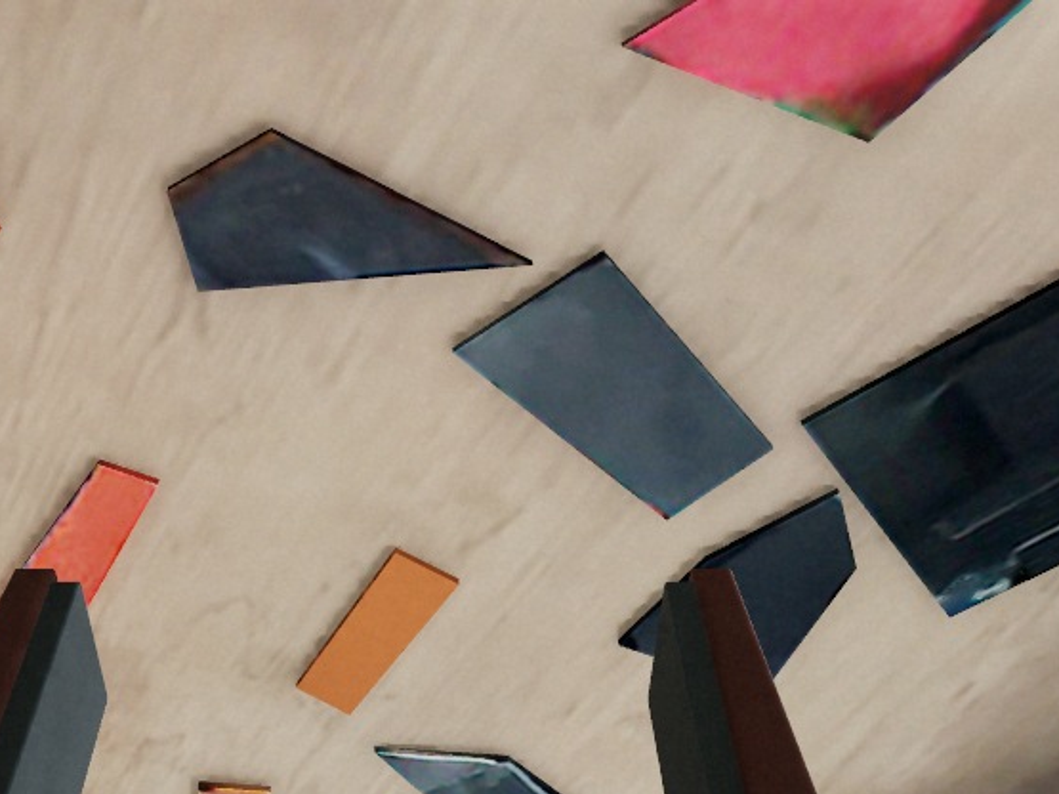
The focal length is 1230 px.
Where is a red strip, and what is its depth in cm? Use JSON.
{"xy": [103, 520], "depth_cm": 26.8}
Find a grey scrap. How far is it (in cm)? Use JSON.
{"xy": [550, 363], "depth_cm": 24.4}
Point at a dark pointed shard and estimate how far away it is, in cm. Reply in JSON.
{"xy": [226, 214], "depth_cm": 22.5}
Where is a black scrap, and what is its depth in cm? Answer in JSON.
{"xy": [972, 451], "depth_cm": 25.7}
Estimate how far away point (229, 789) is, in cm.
32.2
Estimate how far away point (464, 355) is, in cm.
24.3
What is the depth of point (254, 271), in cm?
23.2
